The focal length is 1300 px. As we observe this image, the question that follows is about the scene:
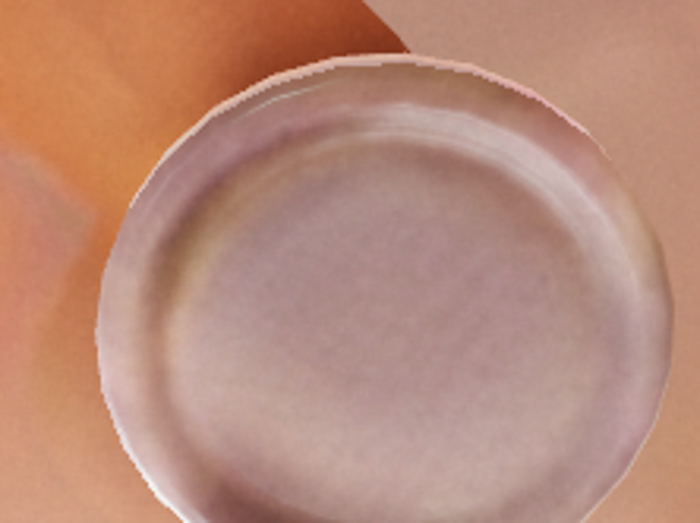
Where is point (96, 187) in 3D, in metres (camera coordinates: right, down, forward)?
(-0.023, -0.007, 0.115)

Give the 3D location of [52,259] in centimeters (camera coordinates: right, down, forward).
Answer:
(-2.7, 0.0, 11.7)

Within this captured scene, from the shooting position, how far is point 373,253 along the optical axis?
9.1cm

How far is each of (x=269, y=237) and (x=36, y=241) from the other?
34mm

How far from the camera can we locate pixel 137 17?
0.361 feet

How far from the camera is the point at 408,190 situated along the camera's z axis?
0.294 feet

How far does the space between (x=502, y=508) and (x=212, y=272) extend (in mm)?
28

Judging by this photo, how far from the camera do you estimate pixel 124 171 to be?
115 millimetres

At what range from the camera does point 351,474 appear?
3.82 inches

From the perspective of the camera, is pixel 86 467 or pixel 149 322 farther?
pixel 86 467

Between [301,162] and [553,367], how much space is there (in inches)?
0.93

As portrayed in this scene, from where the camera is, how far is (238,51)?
11.1 centimetres

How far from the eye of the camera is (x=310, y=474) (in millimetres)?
97

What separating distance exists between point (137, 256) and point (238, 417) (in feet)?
0.048

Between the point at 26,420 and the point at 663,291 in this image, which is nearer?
the point at 663,291

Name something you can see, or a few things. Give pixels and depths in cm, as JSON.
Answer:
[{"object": "sauce cup", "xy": [279, 370], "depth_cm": 9.4}]

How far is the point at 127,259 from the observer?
89 mm
